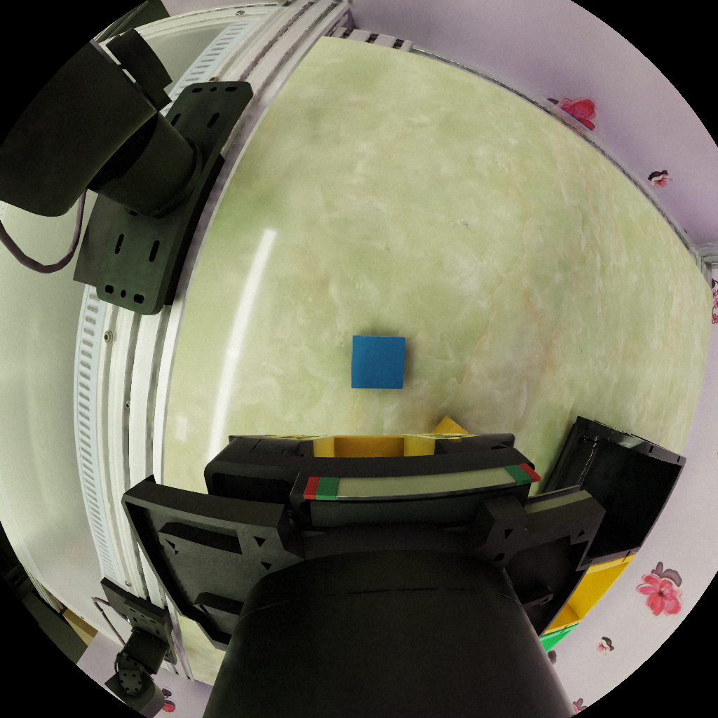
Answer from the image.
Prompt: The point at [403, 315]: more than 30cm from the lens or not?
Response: no

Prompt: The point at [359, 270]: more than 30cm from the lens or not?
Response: no

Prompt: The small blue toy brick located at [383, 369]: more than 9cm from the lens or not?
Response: yes

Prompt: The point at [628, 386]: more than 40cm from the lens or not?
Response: no

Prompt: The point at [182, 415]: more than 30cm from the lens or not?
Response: no

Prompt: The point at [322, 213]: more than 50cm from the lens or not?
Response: no

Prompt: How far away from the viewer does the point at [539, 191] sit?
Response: 19cm

